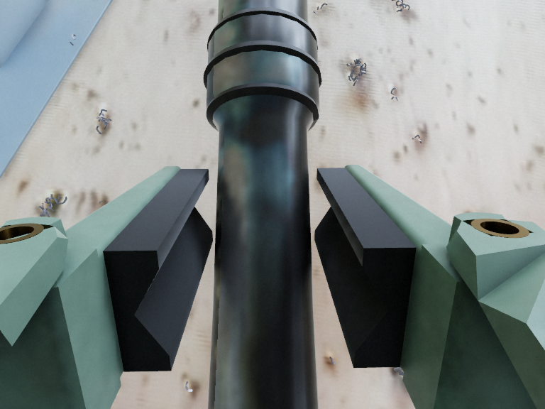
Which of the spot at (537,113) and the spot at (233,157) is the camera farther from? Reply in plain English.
Of the two, the spot at (537,113) and the spot at (233,157), the farther is the spot at (537,113).
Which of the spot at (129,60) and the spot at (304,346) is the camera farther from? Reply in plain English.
Of the two, the spot at (129,60) and the spot at (304,346), the farther is the spot at (129,60).
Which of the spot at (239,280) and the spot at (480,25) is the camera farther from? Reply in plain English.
Of the two, the spot at (239,280) and the spot at (480,25), the farther is the spot at (480,25).
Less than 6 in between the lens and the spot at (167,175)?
Yep.
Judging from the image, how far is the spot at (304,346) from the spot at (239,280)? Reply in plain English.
The straight-line distance between the spot at (304,346) and the spot at (239,280) is 0.8 in.
